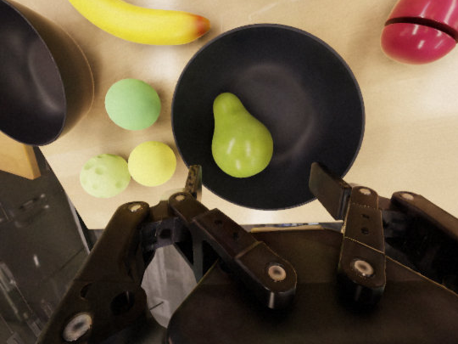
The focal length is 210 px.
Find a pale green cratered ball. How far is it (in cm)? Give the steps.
Position in the image: (92, 178)
Edge pixels: (105, 153), (105, 197)
Apparent span = 197 - 153 = 44 px
Actual span ≈ 6.2 cm
Depth = focal length * actual span / apparent span = 210 * 6.2 / 44 = 29.6 cm
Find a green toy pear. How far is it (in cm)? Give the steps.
Position in the image: (254, 142)
Edge pixels: (242, 105), (242, 177)
Apparent span = 177 - 105 = 72 px
Actual span ≈ 7.5 cm
Depth = focal length * actual span / apparent span = 210 * 7.5 / 72 = 21.9 cm
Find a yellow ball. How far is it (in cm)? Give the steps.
Position in the image: (153, 162)
Edge pixels: (152, 141), (152, 185)
Apparent span = 185 - 141 = 44 px
Actual span ≈ 5.6 cm
Depth = focal length * actual span / apparent span = 210 * 5.6 / 44 = 26.7 cm
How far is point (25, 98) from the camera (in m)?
0.316
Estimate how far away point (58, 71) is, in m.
0.223
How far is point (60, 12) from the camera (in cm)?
26.9
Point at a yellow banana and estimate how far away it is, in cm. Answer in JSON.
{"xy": [140, 25], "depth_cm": 21.2}
